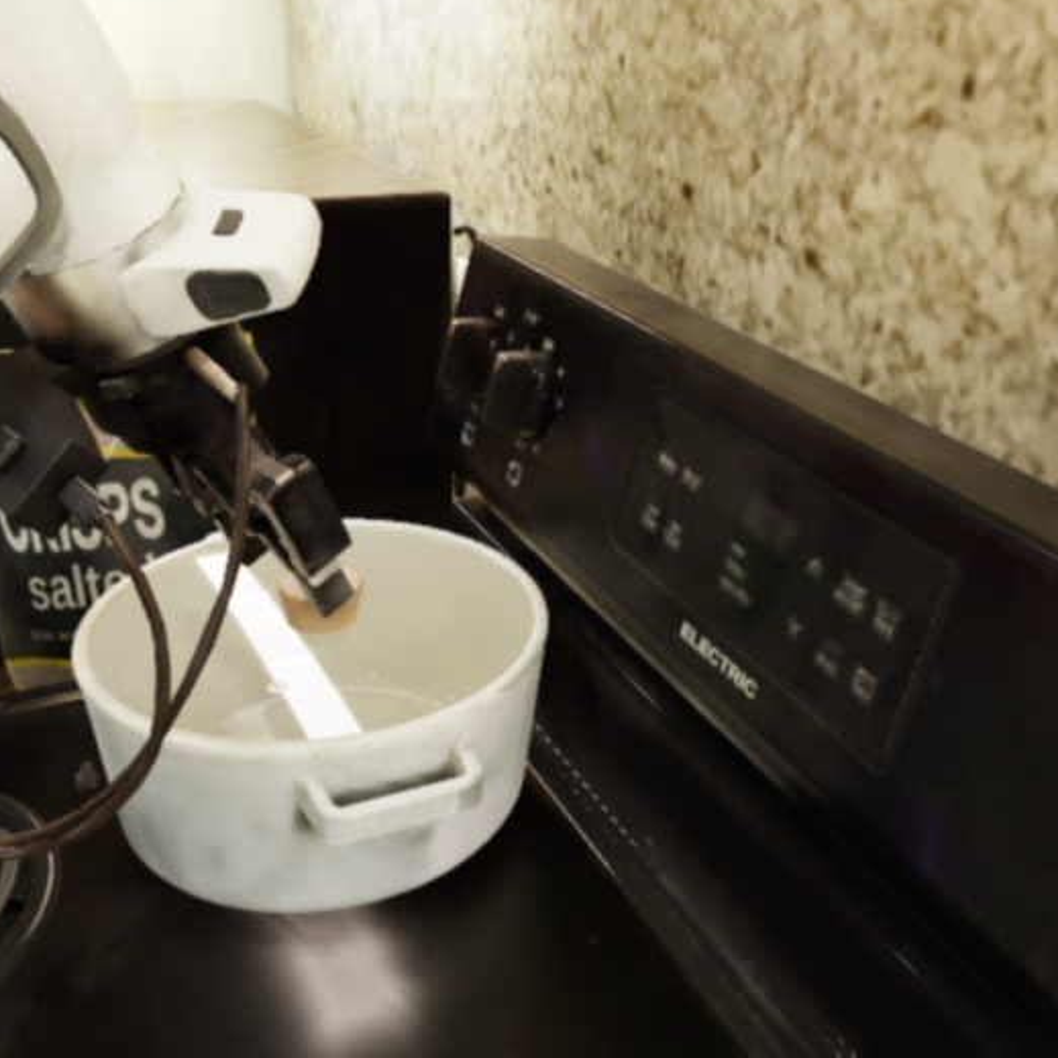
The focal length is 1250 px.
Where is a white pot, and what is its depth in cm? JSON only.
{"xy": [253, 844], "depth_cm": 59.8}
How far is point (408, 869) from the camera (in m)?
0.632
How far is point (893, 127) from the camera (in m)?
0.610
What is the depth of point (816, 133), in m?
0.663
